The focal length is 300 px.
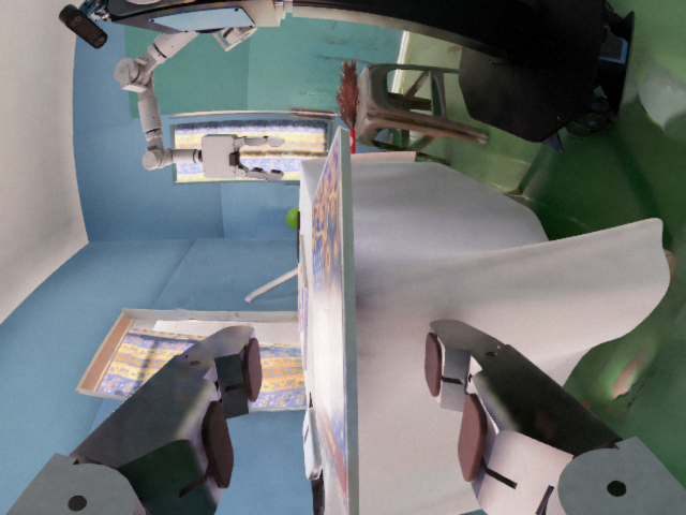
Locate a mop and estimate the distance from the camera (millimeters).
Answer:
(270, 285), 1482 millimeters

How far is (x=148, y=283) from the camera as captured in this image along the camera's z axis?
5.161 feet

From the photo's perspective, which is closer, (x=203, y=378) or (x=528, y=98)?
(x=203, y=378)

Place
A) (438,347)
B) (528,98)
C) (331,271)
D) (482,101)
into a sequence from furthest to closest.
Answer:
(482,101), (528,98), (331,271), (438,347)

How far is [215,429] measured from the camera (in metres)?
0.077

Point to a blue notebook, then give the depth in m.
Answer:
[306, 296], 0.464 m

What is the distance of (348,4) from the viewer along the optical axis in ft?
1.300

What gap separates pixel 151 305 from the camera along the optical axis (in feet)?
4.553

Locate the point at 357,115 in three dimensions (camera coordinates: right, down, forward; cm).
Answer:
(5.9, -58.3, 112.8)

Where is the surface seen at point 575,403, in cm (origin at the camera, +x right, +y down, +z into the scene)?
(6.8, 4.3, 6.1)

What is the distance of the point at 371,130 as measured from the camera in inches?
42.29

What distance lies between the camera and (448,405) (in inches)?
4.90

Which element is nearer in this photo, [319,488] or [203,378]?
[203,378]

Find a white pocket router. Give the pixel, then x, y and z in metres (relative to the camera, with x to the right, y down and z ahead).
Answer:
[311, 439], at (-0.043, 0.247, 0.352)

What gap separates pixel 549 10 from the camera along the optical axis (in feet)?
1.213

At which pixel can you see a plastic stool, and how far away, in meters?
[382,108], 0.981 meters

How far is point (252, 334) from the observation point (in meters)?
0.154

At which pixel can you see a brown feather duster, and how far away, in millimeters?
(346, 100), 1081 millimeters

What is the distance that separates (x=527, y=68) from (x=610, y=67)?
20.3 cm

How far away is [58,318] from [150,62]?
1.465m

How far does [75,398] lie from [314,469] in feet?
3.778

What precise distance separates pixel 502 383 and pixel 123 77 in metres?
1.098
